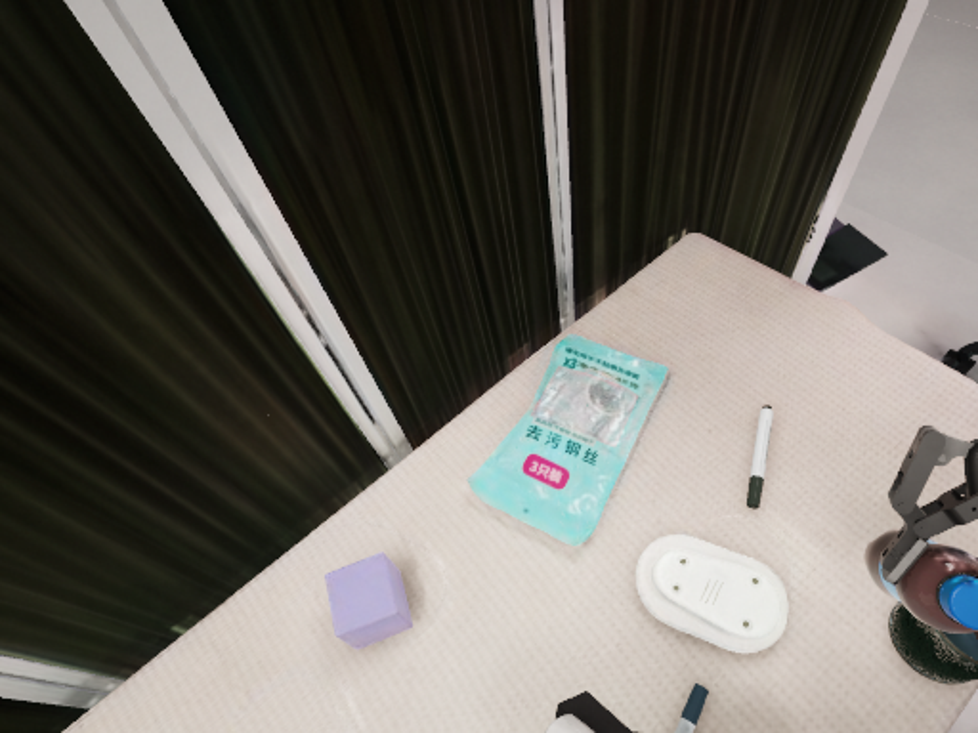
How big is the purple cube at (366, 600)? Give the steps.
True span ≈ 9.1 cm
Endpoints: (351, 563), (382, 639)
Span in pixels = √((382 - 351)² + (639 - 563)²) = 82 px
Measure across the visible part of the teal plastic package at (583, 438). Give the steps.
True span ≈ 14.5 cm
Endpoints: (527, 410), (626, 459)
Span in pixels = √((626 - 527)² + (459 - 410)²) = 110 px
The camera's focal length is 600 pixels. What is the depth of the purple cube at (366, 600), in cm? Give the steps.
Distance from the camera = focal length × true span / span in pixels = 600 × 9.1 / 82 = 66.6 cm
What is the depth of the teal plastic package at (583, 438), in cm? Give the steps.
Distance from the camera = focal length × true span / span in pixels = 600 × 14.5 / 110 = 79.1 cm
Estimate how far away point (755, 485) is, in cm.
70.2
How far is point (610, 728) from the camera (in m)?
0.345
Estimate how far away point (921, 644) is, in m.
0.553
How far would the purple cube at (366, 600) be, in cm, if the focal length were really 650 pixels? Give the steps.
Distance from the camera = focal length × true span / span in pixels = 650 × 9.1 / 82 = 72.1 cm
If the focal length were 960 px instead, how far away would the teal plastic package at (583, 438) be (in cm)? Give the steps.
Distance from the camera = focal length × true span / span in pixels = 960 × 14.5 / 110 = 126.5 cm
